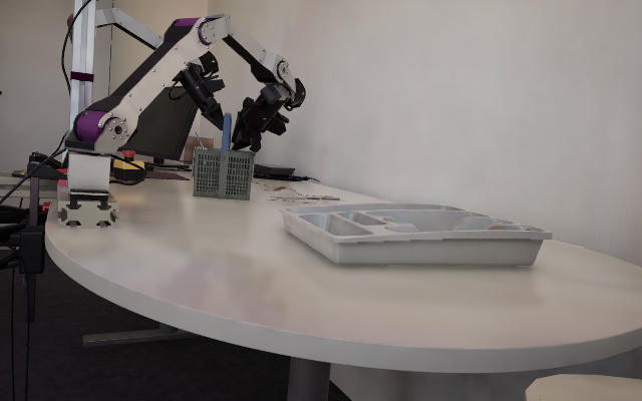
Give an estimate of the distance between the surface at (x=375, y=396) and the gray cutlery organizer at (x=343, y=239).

About 4.0 ft.

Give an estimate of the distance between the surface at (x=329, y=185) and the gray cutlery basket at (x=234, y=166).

About 2.5 ft.

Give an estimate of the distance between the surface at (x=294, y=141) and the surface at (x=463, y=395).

About 4.5 ft.

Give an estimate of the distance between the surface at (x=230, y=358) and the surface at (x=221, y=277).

About 5.4 ft.

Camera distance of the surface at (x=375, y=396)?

About 5.5 ft.

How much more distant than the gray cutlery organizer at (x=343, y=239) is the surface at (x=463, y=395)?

About 2.3 ft.

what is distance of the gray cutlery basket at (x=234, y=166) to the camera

About 4.3 ft.

